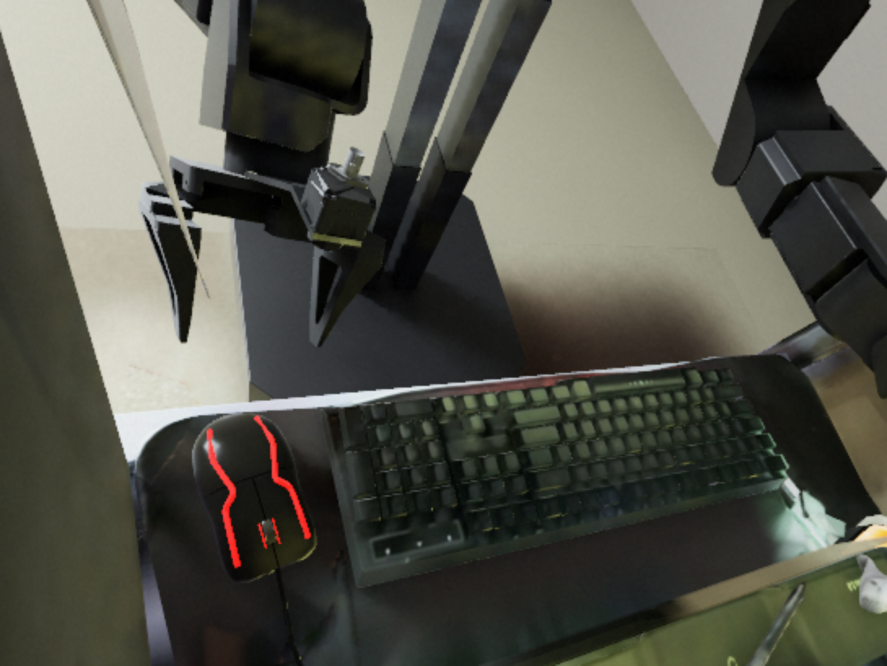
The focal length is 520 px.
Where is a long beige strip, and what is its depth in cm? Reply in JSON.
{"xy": [111, 2], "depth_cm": 11.4}
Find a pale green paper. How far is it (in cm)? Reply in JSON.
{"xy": [824, 528], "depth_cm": 55.3}
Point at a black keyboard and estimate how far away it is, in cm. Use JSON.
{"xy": [471, 486], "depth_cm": 41.1}
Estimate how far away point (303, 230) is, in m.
0.295
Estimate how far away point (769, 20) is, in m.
0.553
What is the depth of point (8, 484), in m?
0.097
